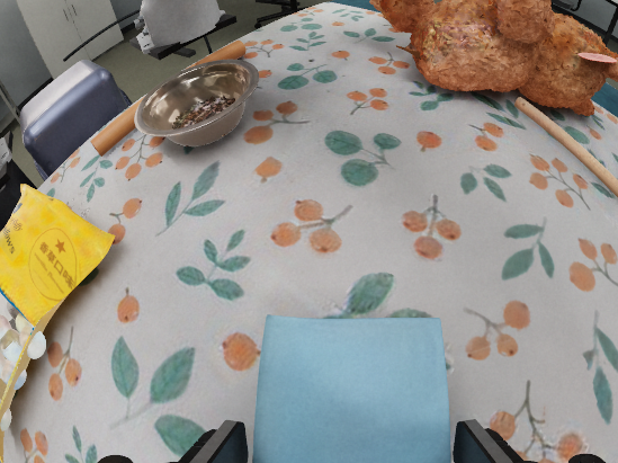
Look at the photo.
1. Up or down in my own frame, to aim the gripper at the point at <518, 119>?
Up
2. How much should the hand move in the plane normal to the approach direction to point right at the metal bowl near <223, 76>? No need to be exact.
Left by 14 cm / up by 28 cm
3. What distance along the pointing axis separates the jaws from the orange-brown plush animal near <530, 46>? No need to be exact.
About 11 cm
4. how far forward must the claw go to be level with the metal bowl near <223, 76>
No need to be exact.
About 16 cm
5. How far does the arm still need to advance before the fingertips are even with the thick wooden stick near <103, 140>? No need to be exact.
About 13 cm
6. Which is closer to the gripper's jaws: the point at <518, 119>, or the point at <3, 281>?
The point at <3, 281>
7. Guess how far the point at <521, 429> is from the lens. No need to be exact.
About 15 cm
